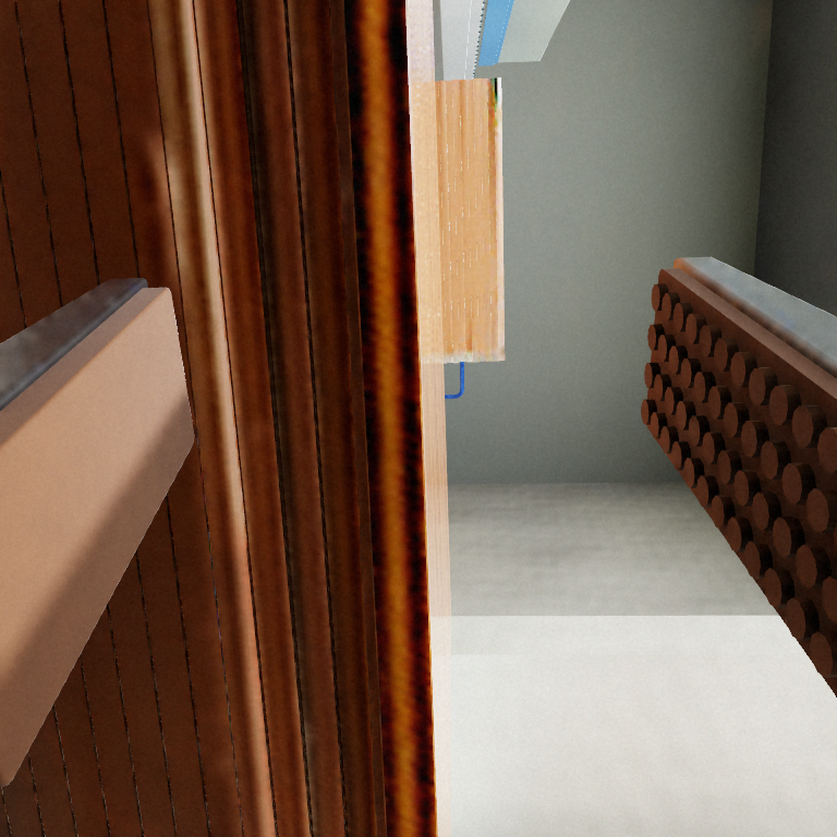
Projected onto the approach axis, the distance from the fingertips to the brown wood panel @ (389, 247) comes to 2.0cm.
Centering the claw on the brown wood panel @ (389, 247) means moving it 0.3cm to the left and 0.8cm up.
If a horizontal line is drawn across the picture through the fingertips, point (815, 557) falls below it.
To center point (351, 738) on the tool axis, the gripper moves 1.5cm to the left and 12.6cm down.
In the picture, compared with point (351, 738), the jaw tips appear higher.
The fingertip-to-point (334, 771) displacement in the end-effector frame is 2.0cm to the left, 13.5cm down and 5.5cm forward.
